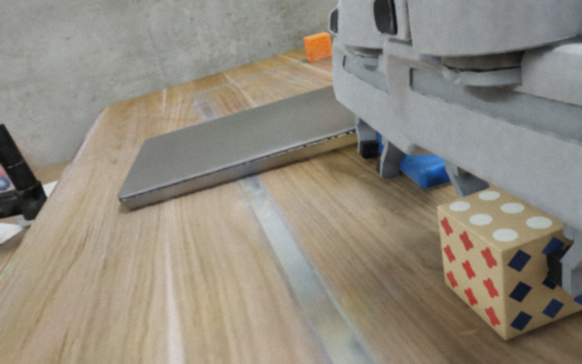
Operator: Is the silver laptop at 299,130 less than 100cm from the camera? Write 1 for yes and 0 for no.
Robot: 1
Operator: How far into the scene is point 366,356, counting from the camera? Tell me briefly.
Robot: Somewhere near 24.8cm.
Operator: closer one? point 373,105 / the orange cube at 316,48
Answer in a sentence.
Robot: It's point 373,105.
Operator: What's the camera-distance offset of point 75,280 beyond point 447,270? Tell me briefly.
Robot: 13.0cm behind.
Operator: Which is farther away in this picture, point 491,29 or point 446,269? Answer in a sentence.
Robot: My answer is point 446,269.
Operator: Can you measure the silver laptop at 299,130 to point 491,29? Tell me briefly.
Robot: About 39.3cm.
Operator: distance camera point 349,14
Tell me briefly.
Robot: Roughly 38.1cm.
